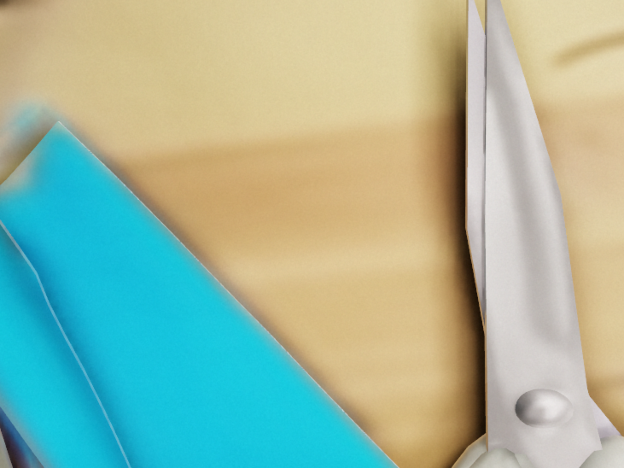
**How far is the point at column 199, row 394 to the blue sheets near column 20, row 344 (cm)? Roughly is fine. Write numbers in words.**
three centimetres

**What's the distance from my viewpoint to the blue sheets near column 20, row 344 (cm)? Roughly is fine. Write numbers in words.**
sixteen centimetres

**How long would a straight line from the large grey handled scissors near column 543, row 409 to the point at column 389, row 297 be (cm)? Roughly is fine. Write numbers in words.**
three centimetres

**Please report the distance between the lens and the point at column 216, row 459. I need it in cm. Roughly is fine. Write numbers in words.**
eighteen centimetres

